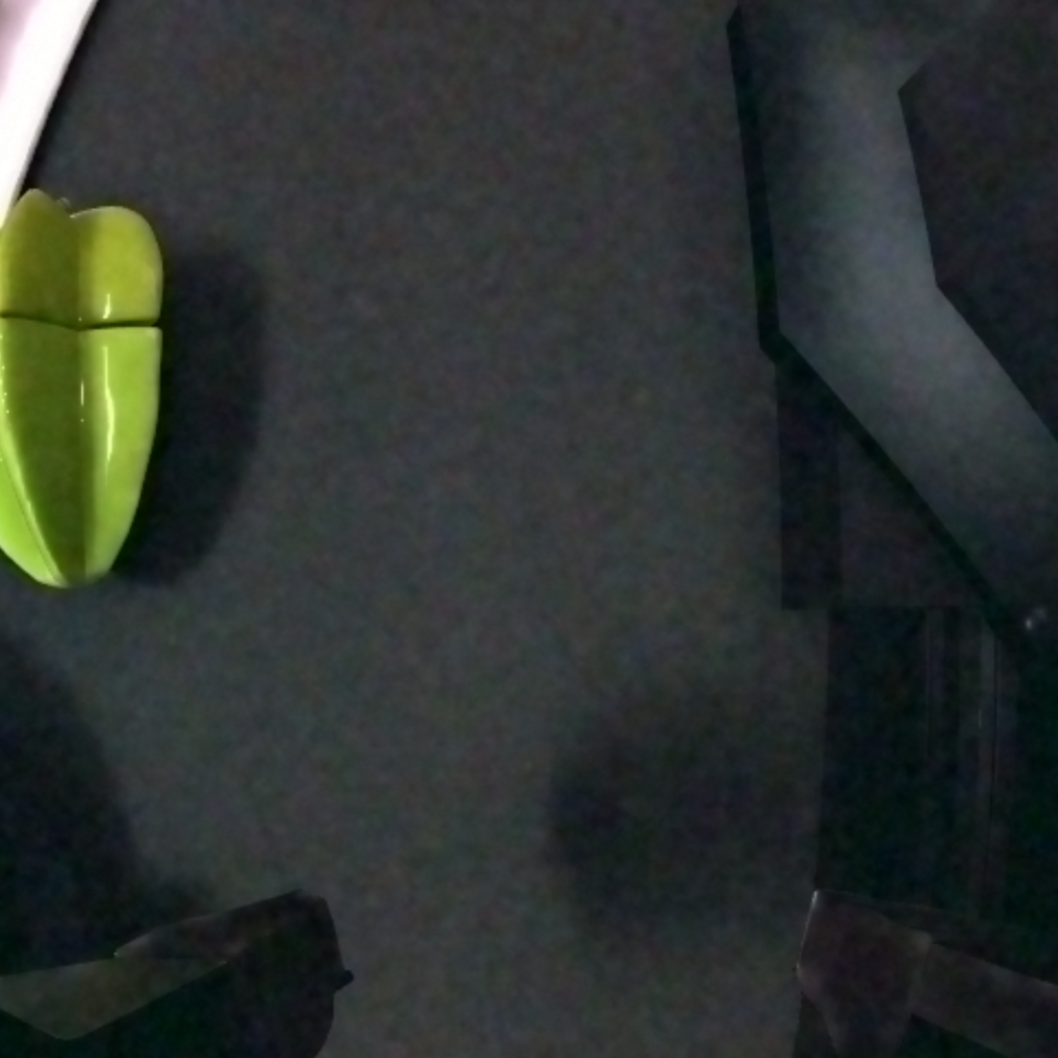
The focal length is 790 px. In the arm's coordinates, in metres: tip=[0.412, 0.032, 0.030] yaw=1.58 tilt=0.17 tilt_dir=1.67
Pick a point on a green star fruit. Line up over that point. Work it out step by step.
Green star fruit: at (58, 484)
Going straight down, the gripper lands at: (512, 836)
Offset right in the image ≈ -0.086 m
Offset up in the image ≈ 0.070 m
Image right, in the arm's axes = (cos(yaw), sin(yaw)) = (cos(1.58), sin(1.58)) = (-0.009, 1.000)
Image up, in the arm's axes = (-sin(yaw), cos(yaw)) = (-1.000, -0.009)
Move = offset right · image right + offset up · image up = -0.086 · (-0.009, 1.000) + 0.070 · (-1.000, -0.009) = (-0.069, -0.087) m
Goal = tip + move = (0.412, 0.032) + (-0.069, -0.087) = (0.343, -0.055) m
Distance to move = √((-0.069)² + (-0.087)²) = 0.111 m
Already lined up (within 0.02 m)? 0.111 ≥ 0.02, so no
